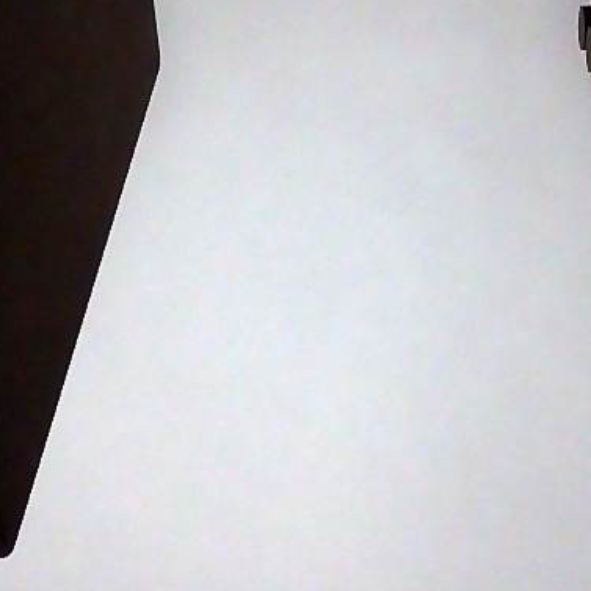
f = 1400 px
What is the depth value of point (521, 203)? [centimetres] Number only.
14.9
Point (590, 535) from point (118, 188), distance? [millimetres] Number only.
115
